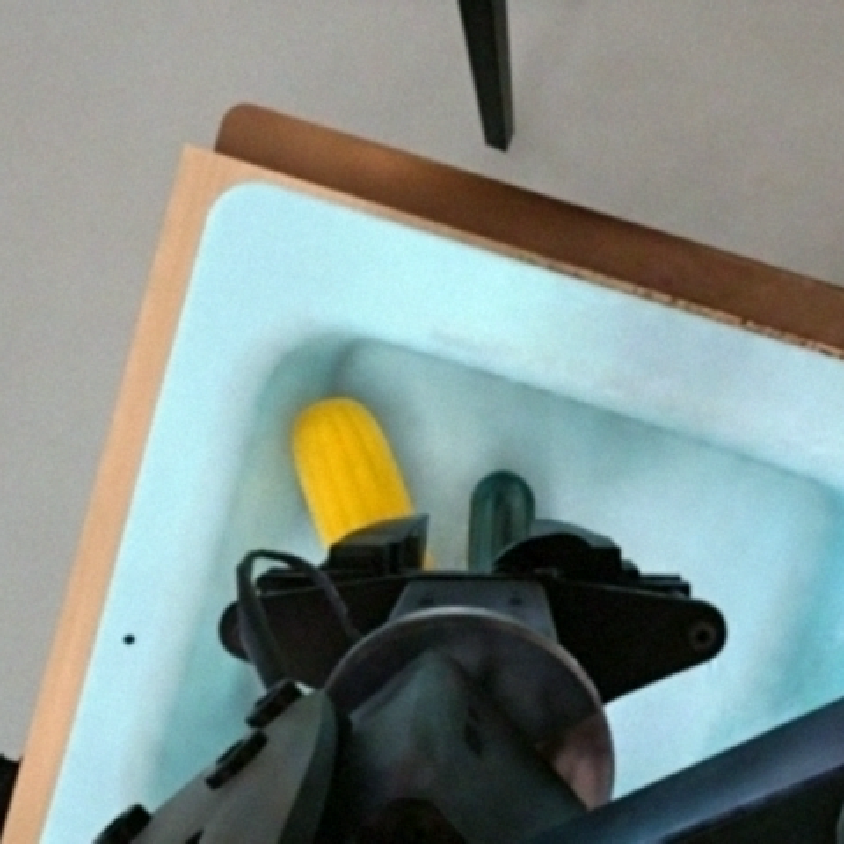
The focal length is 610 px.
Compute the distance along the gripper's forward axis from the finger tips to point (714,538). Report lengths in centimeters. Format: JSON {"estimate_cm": 3.6}
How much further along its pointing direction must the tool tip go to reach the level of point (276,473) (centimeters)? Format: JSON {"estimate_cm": 2.2}
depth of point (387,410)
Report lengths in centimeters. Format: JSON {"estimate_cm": 22.7}
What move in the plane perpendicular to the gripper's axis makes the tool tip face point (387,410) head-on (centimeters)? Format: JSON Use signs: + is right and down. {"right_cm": -3.5, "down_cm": -4.5}
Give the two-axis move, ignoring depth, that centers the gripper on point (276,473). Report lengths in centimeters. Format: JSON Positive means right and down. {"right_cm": -7.0, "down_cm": -2.3}
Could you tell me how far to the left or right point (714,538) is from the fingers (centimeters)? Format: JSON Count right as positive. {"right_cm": 8.5}
